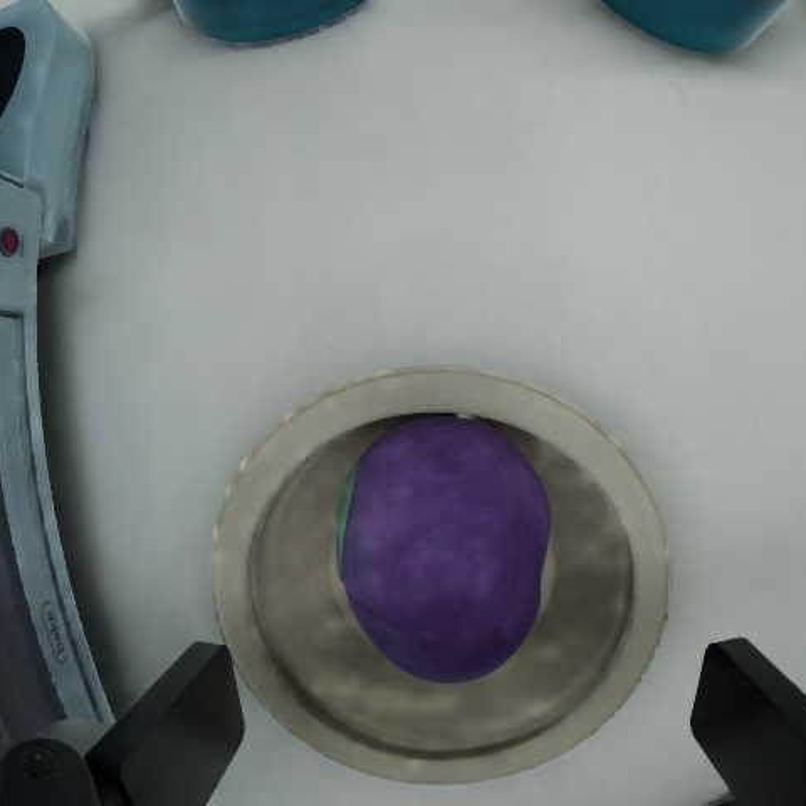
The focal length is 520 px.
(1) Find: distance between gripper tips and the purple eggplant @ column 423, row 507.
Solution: approximately 4.5 centimetres
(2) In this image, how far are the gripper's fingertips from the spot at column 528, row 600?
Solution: approximately 5.5 centimetres
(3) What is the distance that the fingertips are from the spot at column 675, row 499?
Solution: approximately 13.5 centimetres
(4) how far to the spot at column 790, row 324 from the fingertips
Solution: approximately 19.4 centimetres
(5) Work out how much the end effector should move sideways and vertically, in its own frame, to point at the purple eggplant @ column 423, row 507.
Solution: left: 1.1 centimetres, up: 2.4 centimetres
